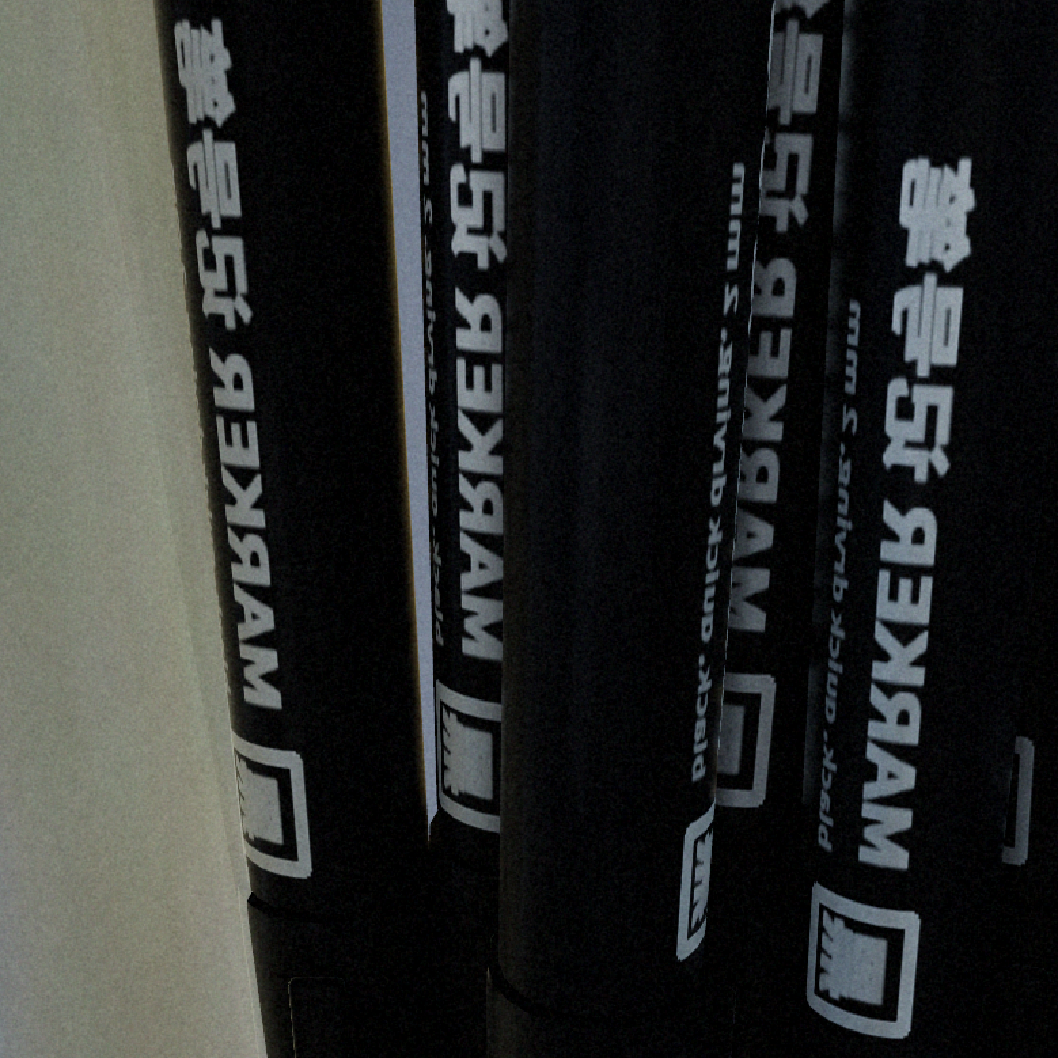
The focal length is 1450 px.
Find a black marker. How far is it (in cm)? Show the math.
Position in the image: (633, 499)
Edge pixels: (505, 414), (743, 417)
Apparent span = √((743 - 505)² + (417 - 414)²) = 238 px
Physical span ≈ 1.3 cm
Distance from the camera = focal length × physical span / apparent span = 1450 × 1.3 / 238 = 7.9 cm
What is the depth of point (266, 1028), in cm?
10.9
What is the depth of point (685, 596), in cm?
8.1
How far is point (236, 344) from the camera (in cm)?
8.9
